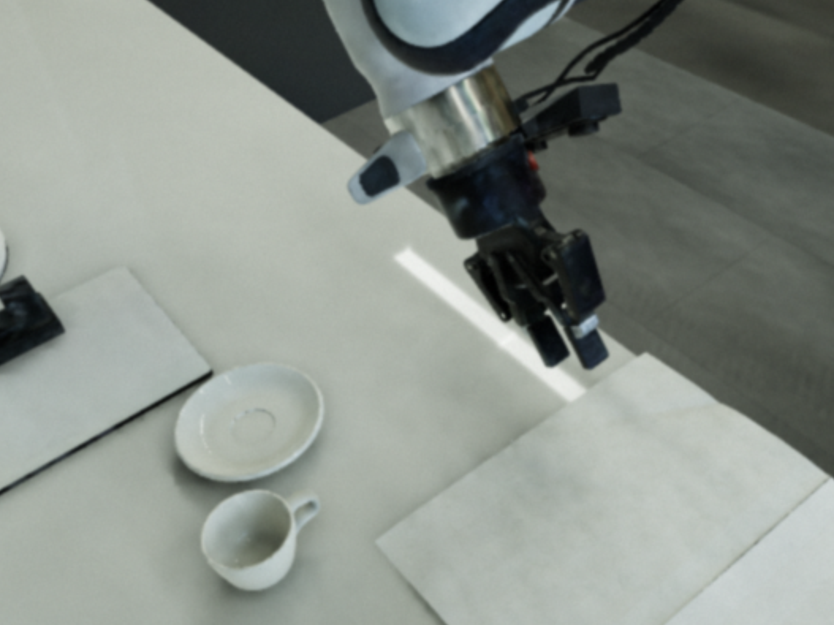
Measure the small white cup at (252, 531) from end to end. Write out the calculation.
Real span ≈ 6.6 cm
Edge pixels: (228, 580), (273, 492)
Span in the image = √((273 - 228)² + (580 - 492)²) = 99 px
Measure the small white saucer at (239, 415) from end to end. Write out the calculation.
Real span ≈ 12.2 cm
Edge pixels: (179, 457), (317, 387)
Span in the image = √((317 - 179)² + (457 - 387)²) = 155 px
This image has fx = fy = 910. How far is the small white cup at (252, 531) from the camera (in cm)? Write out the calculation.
Depth = focal length × real span / span in the image = 910 × 6.6 / 99 = 60.7 cm
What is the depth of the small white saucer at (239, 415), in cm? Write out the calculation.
Depth = focal length × real span / span in the image = 910 × 12.2 / 155 = 71.6 cm
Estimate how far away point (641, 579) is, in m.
0.622
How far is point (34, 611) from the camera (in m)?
0.651
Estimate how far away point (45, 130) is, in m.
1.149
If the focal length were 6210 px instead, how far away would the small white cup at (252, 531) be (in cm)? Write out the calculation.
Depth = focal length × real span / span in the image = 6210 × 6.6 / 99 = 414.0 cm
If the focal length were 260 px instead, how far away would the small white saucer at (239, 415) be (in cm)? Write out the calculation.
Depth = focal length × real span / span in the image = 260 × 12.2 / 155 = 20.5 cm
